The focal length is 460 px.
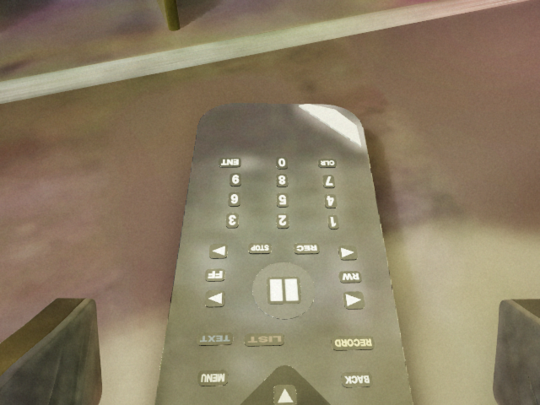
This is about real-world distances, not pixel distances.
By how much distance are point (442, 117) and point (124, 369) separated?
0.156 metres

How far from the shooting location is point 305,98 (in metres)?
0.202

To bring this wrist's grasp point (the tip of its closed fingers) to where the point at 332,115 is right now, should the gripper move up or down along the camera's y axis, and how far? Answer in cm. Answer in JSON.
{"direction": "up", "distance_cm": 5.6}

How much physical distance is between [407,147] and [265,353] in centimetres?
11.3

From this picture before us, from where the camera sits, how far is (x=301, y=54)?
22.2 cm

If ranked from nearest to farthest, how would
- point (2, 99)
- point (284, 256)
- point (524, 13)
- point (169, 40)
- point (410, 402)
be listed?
1. point (410, 402)
2. point (284, 256)
3. point (2, 99)
4. point (169, 40)
5. point (524, 13)

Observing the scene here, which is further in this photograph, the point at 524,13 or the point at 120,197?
the point at 524,13

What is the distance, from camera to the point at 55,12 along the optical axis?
233mm

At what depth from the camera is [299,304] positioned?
0.111 m

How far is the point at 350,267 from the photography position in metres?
0.118

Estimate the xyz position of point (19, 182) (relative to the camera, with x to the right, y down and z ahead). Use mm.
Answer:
(-92, -7, 169)

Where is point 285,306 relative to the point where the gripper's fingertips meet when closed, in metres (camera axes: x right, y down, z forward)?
(-0.002, -0.001, 0.012)

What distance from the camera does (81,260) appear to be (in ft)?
0.488

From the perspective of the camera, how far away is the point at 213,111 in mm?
156

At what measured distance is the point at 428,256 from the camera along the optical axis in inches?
5.98

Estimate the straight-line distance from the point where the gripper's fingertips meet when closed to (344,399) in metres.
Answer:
0.019

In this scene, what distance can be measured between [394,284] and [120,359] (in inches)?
3.35

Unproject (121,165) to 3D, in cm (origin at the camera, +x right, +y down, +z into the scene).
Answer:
(-5.7, -1.4, 17.5)

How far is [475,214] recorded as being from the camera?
0.535ft

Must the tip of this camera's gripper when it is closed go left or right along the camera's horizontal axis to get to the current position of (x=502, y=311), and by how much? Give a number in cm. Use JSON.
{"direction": "right", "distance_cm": 3.9}

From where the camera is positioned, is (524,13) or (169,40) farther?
(524,13)

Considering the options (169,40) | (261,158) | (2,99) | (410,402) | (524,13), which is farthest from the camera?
(524,13)

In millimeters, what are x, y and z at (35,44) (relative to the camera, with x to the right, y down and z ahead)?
(-110, -74, 215)

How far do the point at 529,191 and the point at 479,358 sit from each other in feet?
0.238

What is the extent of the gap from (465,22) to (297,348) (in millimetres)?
212

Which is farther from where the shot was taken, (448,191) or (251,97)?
(251,97)

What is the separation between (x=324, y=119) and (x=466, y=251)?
6.5cm
